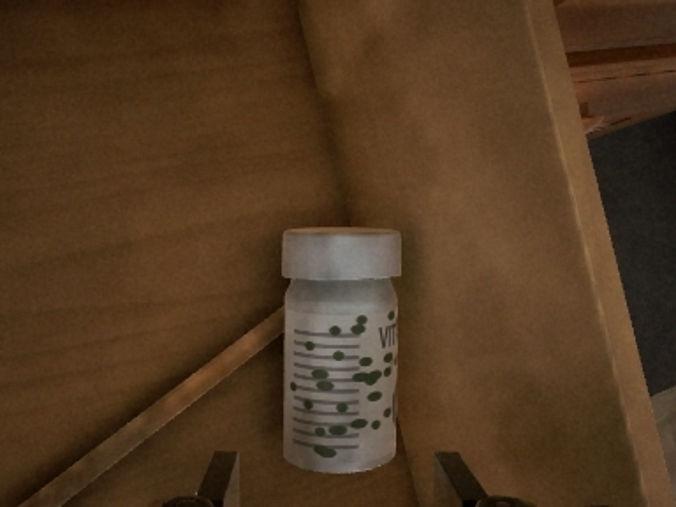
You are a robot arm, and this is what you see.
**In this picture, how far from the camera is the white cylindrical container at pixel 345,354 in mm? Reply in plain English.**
It's about 211 mm away.

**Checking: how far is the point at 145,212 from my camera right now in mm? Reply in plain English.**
Maybe 226 mm.

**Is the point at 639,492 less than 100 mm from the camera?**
no

